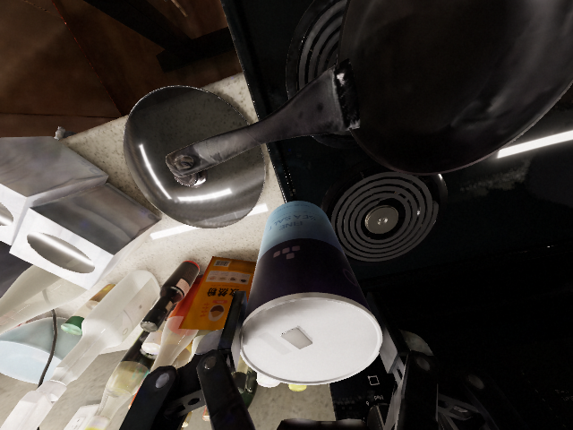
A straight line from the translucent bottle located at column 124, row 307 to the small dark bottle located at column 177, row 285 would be 127 millimetres long.
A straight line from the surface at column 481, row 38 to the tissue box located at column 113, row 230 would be 597 millimetres long.
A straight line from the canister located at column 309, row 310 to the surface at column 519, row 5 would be 400 millimetres long.
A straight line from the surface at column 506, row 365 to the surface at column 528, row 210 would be 274 millimetres long.
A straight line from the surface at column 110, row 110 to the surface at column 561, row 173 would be 1566 millimetres long.
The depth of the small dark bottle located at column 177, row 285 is 386 millimetres.
